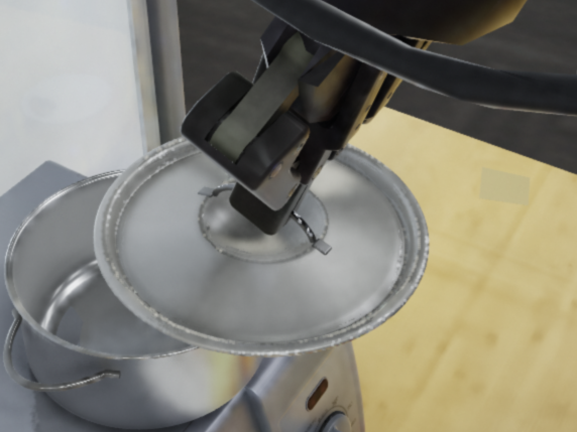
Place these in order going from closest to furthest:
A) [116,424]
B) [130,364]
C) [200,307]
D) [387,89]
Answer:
[387,89] < [200,307] < [130,364] < [116,424]

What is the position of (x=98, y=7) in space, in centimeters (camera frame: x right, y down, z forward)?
(-14.7, -16.1, 79.2)

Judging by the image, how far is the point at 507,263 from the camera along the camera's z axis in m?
0.897

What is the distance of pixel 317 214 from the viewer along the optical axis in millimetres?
382

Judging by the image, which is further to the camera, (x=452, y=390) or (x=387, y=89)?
(x=452, y=390)

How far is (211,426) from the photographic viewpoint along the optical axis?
46.1 cm

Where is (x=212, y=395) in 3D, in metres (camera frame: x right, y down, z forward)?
(-0.033, 0.079, 0.454)

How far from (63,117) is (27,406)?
14.71 inches

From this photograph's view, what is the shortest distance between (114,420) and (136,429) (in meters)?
0.013

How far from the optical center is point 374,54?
14.5cm

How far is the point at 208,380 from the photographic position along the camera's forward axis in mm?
445

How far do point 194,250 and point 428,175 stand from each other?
64.0 cm

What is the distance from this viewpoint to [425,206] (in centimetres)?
94.8

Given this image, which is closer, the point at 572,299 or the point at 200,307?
the point at 200,307

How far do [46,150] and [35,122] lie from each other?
1.22 inches

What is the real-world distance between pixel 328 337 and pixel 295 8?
0.650 ft

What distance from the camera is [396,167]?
0.989m

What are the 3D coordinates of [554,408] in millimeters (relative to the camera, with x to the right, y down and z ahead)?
(201, 146, 782)

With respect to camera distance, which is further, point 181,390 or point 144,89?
point 144,89

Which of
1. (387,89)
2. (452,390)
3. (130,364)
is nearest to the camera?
(387,89)

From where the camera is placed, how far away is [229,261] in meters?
0.361

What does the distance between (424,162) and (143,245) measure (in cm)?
65.4

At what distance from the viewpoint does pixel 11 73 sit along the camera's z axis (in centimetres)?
72.3
